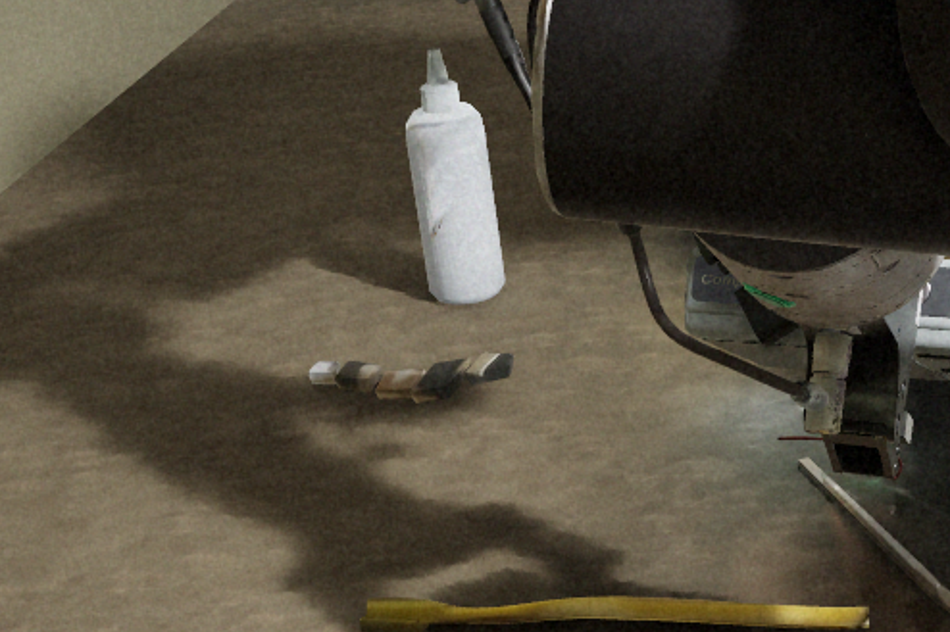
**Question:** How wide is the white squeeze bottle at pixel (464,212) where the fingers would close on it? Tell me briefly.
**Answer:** About 3.8 centimetres across.

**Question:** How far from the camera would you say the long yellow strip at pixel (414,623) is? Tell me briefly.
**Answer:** That's 87.1 centimetres.

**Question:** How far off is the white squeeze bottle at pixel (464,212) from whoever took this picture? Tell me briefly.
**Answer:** The depth is 114.9 centimetres.

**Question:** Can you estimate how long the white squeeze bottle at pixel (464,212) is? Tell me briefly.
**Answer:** around 12.9 centimetres

